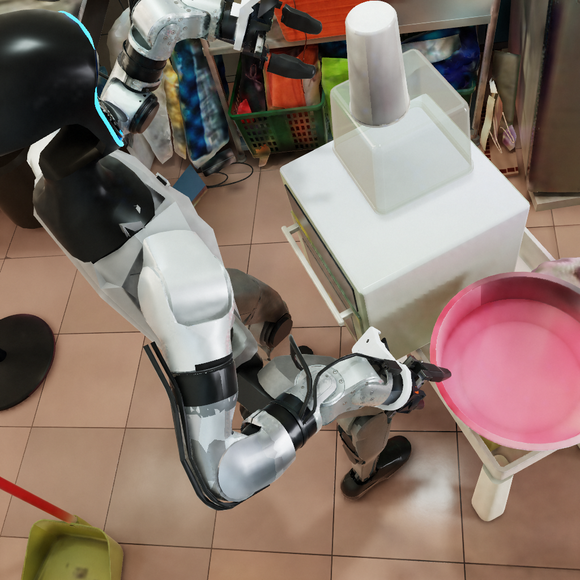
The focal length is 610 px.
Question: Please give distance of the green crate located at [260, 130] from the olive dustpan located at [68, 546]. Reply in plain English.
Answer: From the green crate located at [260, 130] to the olive dustpan located at [68, 546] it is 1.304 m.

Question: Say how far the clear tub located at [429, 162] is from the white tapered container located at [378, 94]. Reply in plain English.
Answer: The distance of the clear tub located at [429, 162] from the white tapered container located at [378, 94] is about 0.148 m.

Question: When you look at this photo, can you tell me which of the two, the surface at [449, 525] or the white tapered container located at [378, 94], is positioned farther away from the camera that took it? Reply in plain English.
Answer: Of the surface at [449, 525] and the white tapered container located at [378, 94], the one sitting further away is the surface at [449, 525].

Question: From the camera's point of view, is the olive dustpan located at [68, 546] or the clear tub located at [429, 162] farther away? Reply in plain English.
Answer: Checking the clear tub located at [429, 162] against the olive dustpan located at [68, 546], the farther from the camera turns out to be the olive dustpan.

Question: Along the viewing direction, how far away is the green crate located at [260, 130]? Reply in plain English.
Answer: The photo places the green crate located at [260, 130] at a depth of 1.922 m.

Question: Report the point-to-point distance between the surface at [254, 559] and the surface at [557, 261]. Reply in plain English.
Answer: Going straight from the surface at [254, 559] to the surface at [557, 261] covers 0.970 m.

